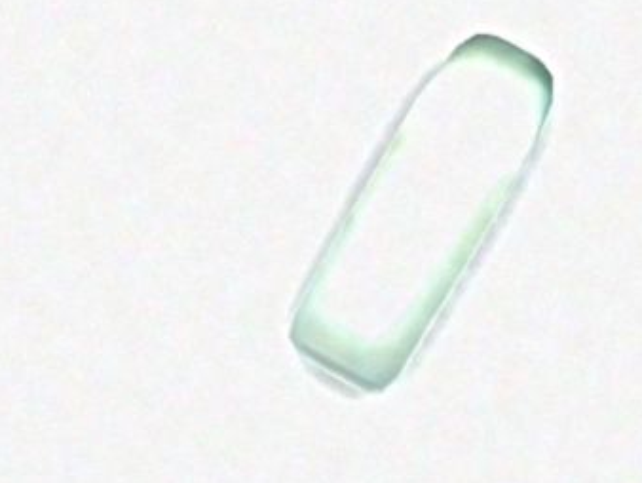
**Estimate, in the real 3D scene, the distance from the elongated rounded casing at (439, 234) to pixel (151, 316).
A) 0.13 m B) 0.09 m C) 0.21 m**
B

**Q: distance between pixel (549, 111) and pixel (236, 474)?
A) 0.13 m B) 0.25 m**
A

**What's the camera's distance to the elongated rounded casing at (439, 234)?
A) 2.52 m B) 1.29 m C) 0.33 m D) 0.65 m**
B

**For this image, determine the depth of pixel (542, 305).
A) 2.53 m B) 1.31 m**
B

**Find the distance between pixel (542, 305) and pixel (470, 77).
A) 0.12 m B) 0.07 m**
B

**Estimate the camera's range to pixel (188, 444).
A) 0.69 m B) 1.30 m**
B

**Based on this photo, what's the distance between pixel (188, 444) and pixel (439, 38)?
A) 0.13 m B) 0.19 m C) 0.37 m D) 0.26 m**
A

